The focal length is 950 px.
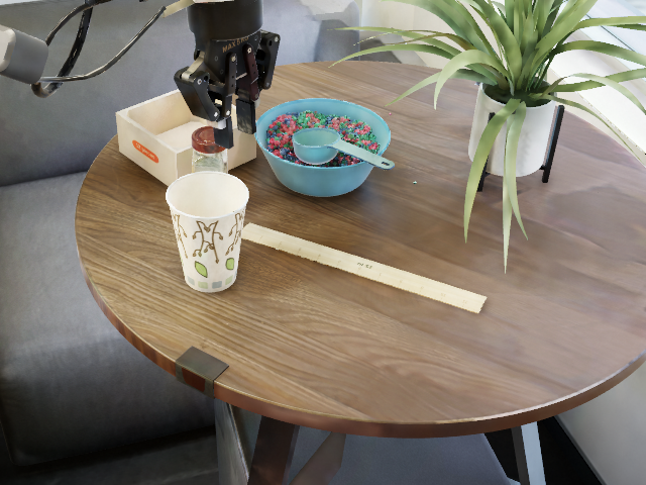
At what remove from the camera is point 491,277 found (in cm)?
109.4

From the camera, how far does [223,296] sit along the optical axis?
3.431 feet

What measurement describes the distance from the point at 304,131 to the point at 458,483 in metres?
0.56

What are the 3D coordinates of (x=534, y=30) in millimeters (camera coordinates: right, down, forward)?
(252, -252, 1126)

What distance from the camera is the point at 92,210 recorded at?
1162mm

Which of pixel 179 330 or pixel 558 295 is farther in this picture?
pixel 558 295

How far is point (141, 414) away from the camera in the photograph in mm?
2088

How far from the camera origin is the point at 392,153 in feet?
4.26

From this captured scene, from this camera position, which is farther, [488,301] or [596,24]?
[596,24]

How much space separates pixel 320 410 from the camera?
0.92 metres

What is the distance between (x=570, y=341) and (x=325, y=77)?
25.06 inches

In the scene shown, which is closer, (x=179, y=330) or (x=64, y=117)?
(x=179, y=330)

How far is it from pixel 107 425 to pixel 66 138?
0.72 m

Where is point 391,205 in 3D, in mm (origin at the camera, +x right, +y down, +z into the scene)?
(86, -47, 1199)

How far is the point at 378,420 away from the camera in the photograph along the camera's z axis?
2.991 feet

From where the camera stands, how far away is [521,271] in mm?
1105

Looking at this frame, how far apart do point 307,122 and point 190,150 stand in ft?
0.56
